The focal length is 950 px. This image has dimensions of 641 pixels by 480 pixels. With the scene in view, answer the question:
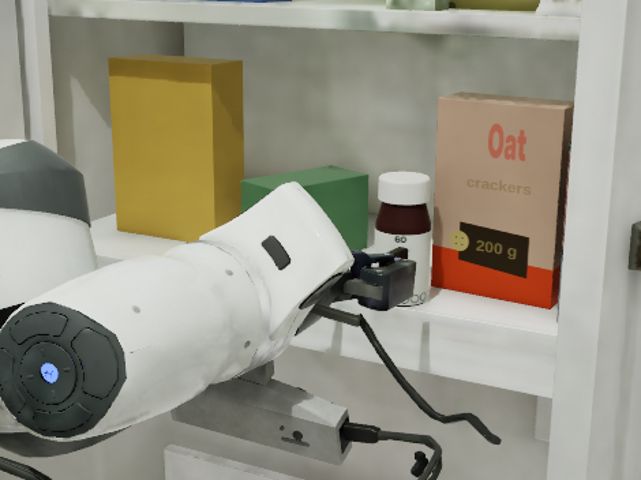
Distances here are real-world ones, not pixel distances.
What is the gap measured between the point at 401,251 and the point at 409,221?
0.07 metres

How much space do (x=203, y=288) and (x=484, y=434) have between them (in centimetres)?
18.2

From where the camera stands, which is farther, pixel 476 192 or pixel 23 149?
pixel 476 192

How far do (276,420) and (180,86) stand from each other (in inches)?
18.25

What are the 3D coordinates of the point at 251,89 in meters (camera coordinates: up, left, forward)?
(0.188, 0.086, 1.185)

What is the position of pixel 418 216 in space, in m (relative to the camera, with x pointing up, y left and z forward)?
(0.021, -0.084, 0.815)

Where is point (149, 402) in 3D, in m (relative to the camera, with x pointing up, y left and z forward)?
(-0.082, 0.086, 0.485)

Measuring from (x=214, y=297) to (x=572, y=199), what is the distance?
229 mm

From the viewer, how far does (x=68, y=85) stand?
3.413 ft

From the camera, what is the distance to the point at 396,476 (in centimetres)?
124.2

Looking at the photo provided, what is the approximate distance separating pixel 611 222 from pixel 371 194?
783mm

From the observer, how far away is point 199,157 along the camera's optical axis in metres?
0.99

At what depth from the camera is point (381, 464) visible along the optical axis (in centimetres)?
124.8

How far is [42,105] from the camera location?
0.97 metres

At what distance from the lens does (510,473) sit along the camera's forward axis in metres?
1.16

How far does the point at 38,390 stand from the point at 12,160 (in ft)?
0.46

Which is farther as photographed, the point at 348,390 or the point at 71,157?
the point at 348,390

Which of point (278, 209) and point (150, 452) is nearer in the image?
point (278, 209)

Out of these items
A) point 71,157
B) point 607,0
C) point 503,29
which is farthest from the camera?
point 71,157

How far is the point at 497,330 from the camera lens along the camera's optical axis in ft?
2.60

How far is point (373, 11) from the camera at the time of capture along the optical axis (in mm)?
802

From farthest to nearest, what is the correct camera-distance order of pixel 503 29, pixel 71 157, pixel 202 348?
pixel 71 157 → pixel 503 29 → pixel 202 348

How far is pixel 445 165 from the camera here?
848 mm
